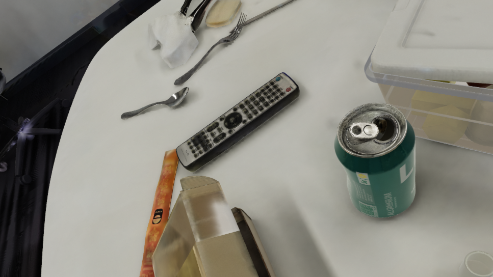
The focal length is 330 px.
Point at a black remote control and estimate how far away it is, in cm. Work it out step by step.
Pixel: (283, 92)
Edge pixels: (181, 163), (294, 81)
Size in pixels = sqrt((294 - 181)**2 + (163 - 81)**2) = 140 px
Actual size ~ 20.4 cm
Depth = focal length * actual size / size in pixels = 330 * 20.4 / 140 = 48.1 cm
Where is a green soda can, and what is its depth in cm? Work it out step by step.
Pixel: (363, 140)
Edge pixels: (338, 160), (415, 160)
Size in pixels = 415 - 338 = 77 px
Actual size ~ 6.4 cm
Depth = focal length * actual size / size in pixels = 330 * 6.4 / 77 = 27.4 cm
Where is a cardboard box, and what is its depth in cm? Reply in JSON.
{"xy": [207, 253], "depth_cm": 28.6}
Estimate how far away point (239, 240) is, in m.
0.295
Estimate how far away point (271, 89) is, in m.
0.482
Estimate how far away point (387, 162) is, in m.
0.261
